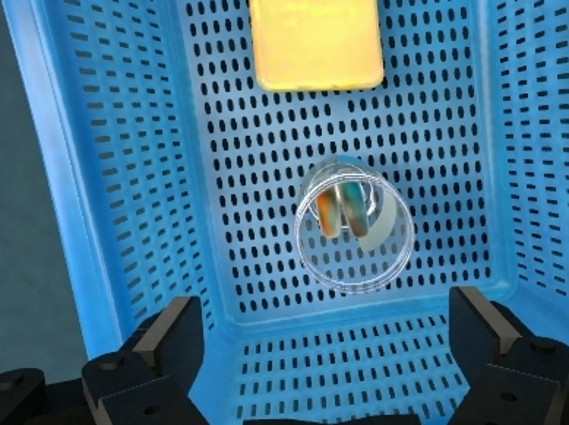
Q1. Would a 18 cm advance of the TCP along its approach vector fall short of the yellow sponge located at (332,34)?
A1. nope

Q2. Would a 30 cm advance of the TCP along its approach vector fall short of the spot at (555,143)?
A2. nope

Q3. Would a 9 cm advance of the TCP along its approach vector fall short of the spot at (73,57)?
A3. nope

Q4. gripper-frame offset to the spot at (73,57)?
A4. It's 10.6 cm left, 8.7 cm up and 6.9 cm forward.

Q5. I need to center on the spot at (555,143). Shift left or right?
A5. Should be right.

